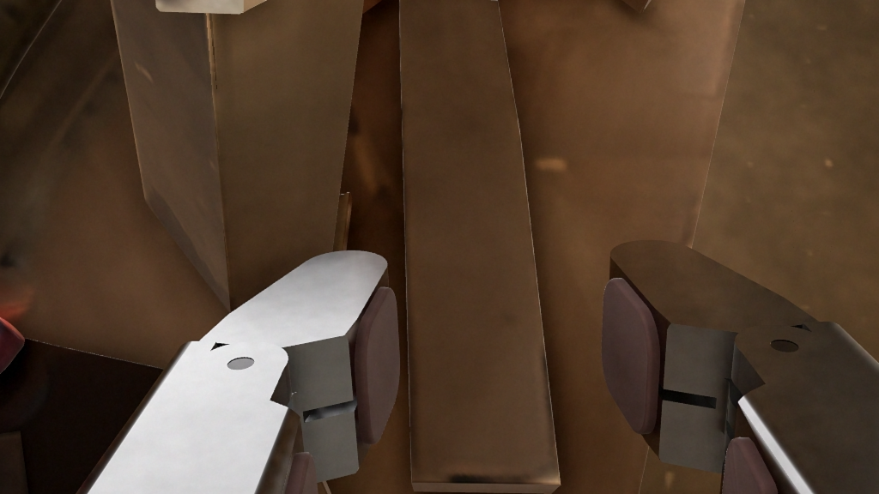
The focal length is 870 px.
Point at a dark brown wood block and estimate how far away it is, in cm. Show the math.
Pixel: (462, 329)
Edges: (405, 248), (533, 245)
Apparent size = sqrt((533 - 405)**2 + (248 - 245)**2) = 128 px
True size ~ 3.7 cm
Distance = focal length * true size / apparent size = 870 * 3.7 / 128 = 25.1 cm
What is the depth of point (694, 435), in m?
0.18
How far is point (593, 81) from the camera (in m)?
0.30
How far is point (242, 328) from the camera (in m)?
0.18
